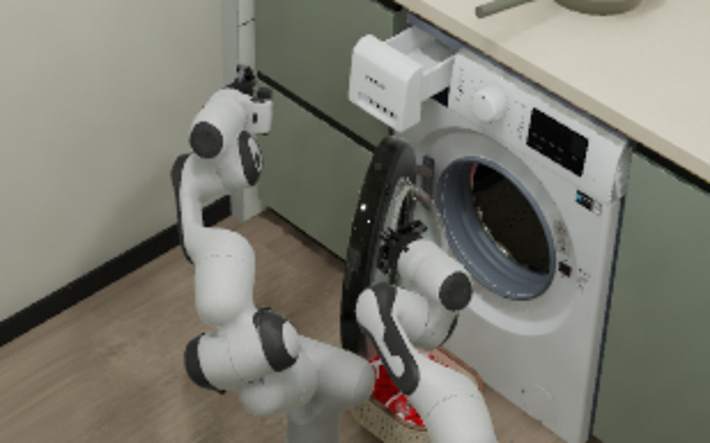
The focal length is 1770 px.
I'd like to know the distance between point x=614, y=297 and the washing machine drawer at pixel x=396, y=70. The distance is about 2.1 feet.
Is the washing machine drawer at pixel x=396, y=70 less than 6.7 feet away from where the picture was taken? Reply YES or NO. NO.
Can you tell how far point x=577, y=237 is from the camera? Looks like 11.6 feet.
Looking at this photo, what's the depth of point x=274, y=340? That's 10.5 feet.
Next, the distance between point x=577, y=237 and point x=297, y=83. Roughly 2.8 feet.
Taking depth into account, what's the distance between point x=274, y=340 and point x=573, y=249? My estimate is 2.4 feet.
